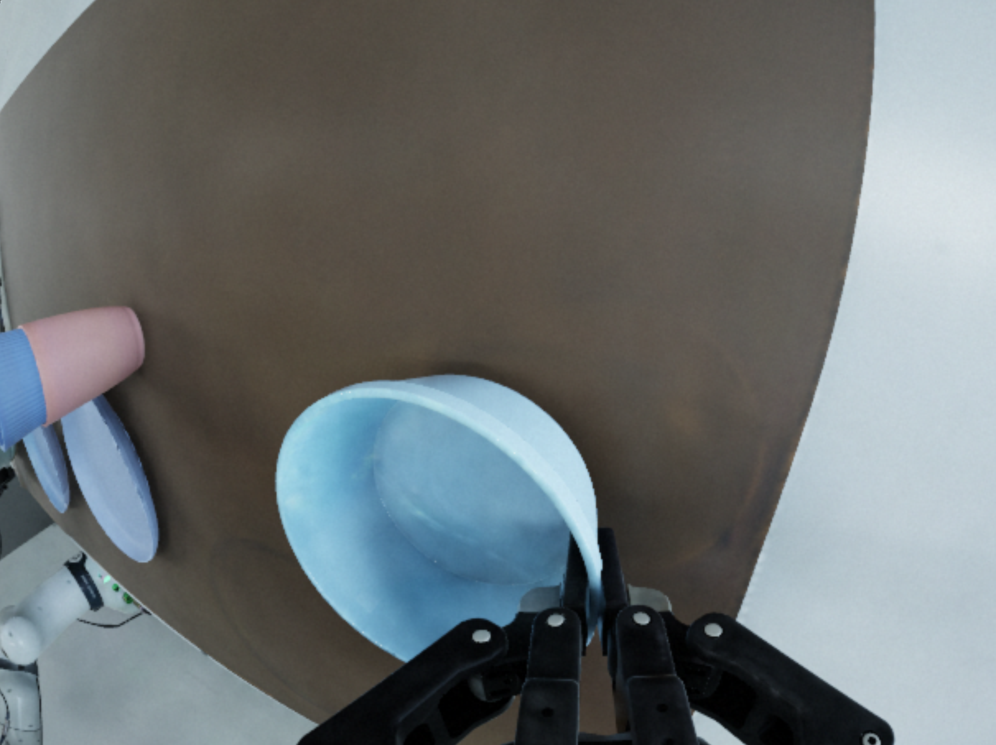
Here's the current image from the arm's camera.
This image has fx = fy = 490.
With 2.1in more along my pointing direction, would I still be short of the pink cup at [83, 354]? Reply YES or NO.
YES.
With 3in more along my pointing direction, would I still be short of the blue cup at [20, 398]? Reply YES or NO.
NO.
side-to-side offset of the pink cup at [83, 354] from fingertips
Left by 13.9in.
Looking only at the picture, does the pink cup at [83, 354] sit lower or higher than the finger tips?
Higher.
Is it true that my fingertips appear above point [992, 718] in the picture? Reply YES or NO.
YES.
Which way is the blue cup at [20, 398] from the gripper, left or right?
Left.
